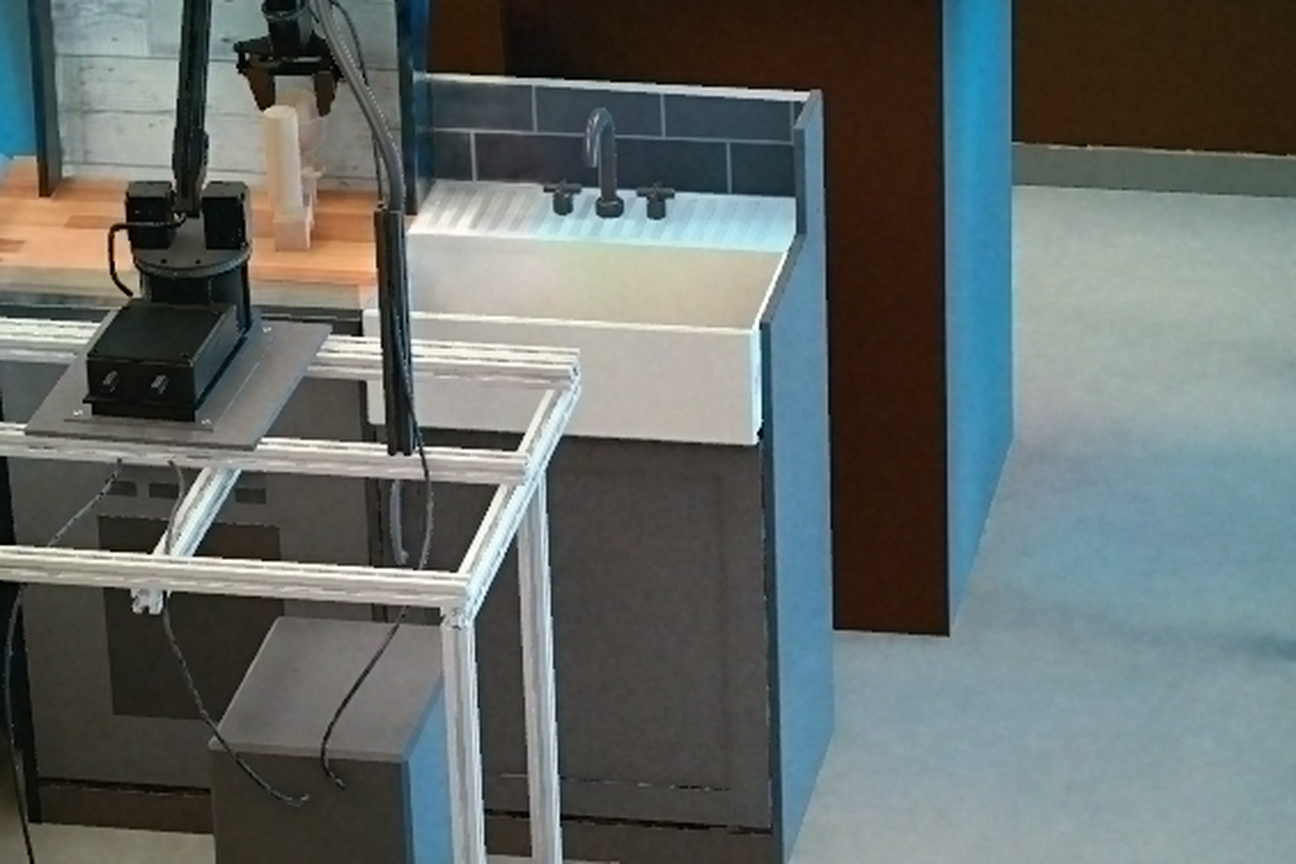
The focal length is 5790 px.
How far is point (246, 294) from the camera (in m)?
4.67
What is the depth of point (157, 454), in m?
4.58
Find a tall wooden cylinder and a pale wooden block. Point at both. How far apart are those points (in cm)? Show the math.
Tall wooden cylinder: pixel (276, 122), depth: about 500.7 cm
Pale wooden block: pixel (297, 239), depth: about 504.1 cm
Gap across the image: about 10.1 cm
Depth gap = 504.1 - 500.7 = 3.4 cm
Distance = sqrt(gap across the image^2 + depth gap^2) = sqrt(10.1^2 + 3.4^2) = 10.7 cm
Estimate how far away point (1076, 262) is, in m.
6.29
